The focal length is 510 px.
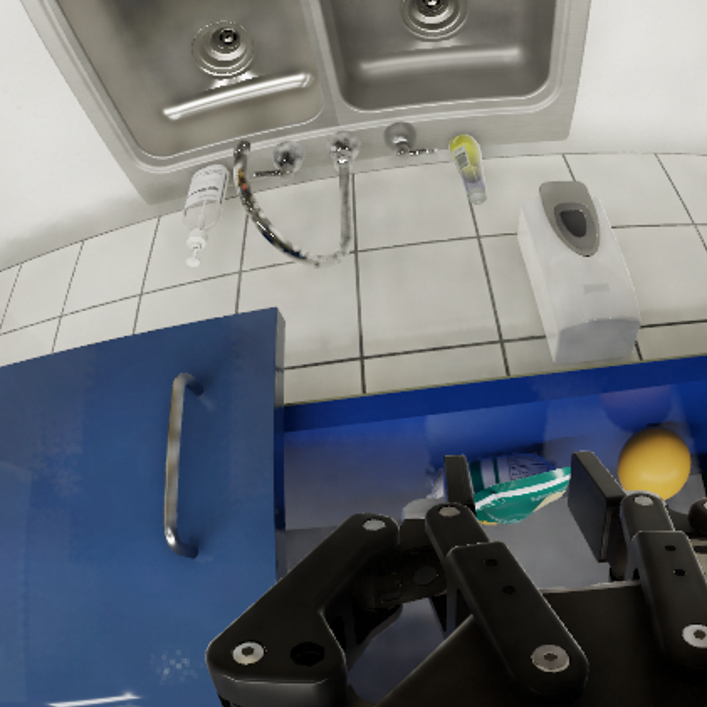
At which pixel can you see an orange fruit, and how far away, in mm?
(644,450), 328 mm

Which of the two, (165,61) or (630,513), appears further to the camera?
(165,61)

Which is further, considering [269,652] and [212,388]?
[212,388]

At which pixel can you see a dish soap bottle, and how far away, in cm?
(467, 158), 81.4 cm

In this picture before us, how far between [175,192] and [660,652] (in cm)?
103.0

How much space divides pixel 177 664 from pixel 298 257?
0.497 m

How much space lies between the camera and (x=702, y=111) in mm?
740

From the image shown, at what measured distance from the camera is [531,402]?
0.967 ft

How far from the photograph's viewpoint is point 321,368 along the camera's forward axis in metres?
0.739

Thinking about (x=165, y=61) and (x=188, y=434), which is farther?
(x=165, y=61)

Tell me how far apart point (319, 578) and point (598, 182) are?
93.6cm

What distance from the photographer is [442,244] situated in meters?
0.810

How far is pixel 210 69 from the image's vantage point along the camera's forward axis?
2.754ft

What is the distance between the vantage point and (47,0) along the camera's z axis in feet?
1.809

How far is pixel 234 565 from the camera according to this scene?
25.9 centimetres

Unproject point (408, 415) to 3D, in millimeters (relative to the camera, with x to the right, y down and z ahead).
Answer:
(34, 38, 306)

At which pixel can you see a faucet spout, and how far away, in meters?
(282,246), 0.621 meters

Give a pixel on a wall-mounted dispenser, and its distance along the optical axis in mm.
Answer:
[578,210], 662 mm

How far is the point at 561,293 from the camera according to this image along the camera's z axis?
24.89 inches

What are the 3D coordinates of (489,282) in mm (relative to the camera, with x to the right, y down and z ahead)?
(207, -111, 759)

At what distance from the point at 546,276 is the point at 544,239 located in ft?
0.197
